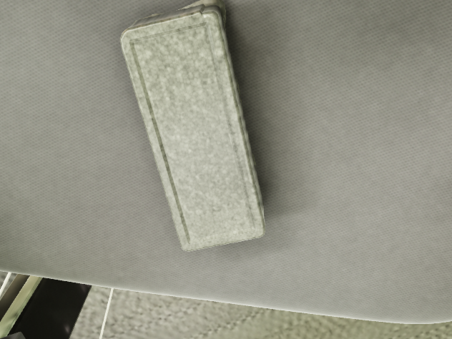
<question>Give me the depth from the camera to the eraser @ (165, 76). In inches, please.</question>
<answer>I'd estimate 9 inches.</answer>
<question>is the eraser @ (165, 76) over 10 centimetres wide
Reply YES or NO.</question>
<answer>NO</answer>
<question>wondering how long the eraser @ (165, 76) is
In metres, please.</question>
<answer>Around 0.13 metres, longest side.</answer>
